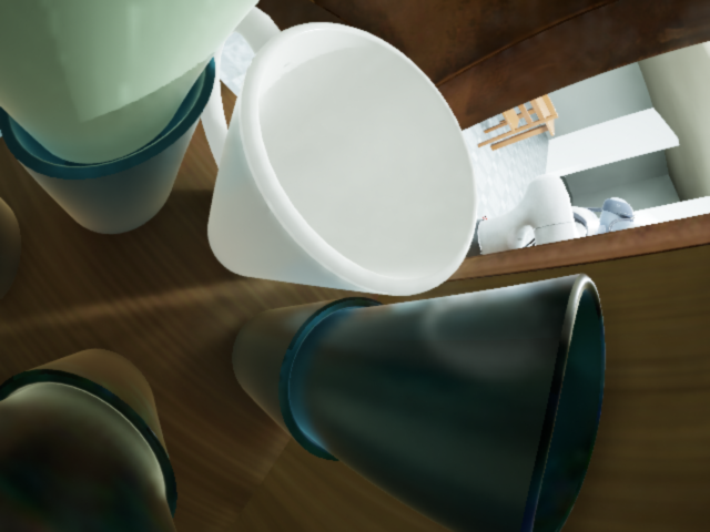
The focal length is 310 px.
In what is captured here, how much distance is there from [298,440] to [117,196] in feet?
0.348

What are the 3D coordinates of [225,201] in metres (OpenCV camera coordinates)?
(-0.038, -0.019, 0.084)

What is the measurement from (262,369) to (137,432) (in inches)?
2.18

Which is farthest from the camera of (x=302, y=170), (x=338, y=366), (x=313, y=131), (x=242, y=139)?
(x=302, y=170)

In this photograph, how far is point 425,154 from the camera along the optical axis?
11.6 cm

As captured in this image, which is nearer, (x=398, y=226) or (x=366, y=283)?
(x=366, y=283)

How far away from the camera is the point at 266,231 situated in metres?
0.067

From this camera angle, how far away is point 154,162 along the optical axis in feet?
0.251

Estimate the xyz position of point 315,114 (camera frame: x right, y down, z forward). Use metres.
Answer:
(-0.017, -0.064, 0.118)

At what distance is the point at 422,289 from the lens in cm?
7.9

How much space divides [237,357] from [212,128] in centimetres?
11.2

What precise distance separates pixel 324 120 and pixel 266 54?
0.215 feet

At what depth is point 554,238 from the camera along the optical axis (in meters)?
0.588

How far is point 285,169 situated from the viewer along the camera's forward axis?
0.506 feet

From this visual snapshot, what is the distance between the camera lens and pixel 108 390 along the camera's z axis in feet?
0.197

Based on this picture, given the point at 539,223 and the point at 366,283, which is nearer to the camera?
the point at 366,283

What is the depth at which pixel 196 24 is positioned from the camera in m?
0.034
